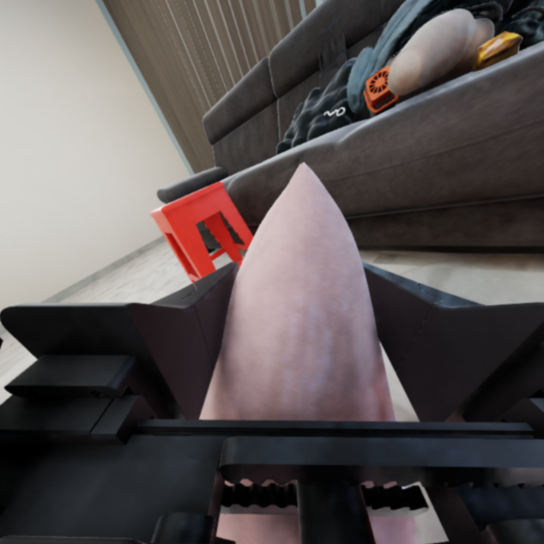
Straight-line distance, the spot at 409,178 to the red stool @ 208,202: 61 centimeters.
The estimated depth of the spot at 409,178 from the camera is 45 centimeters.
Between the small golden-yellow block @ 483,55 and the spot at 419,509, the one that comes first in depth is the spot at 419,509.
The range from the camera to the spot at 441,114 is 38 centimeters.
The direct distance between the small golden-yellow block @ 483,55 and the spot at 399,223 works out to 36 centimeters.
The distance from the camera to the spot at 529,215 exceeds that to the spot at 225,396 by 33 centimeters.
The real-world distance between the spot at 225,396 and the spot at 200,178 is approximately 162 centimeters.
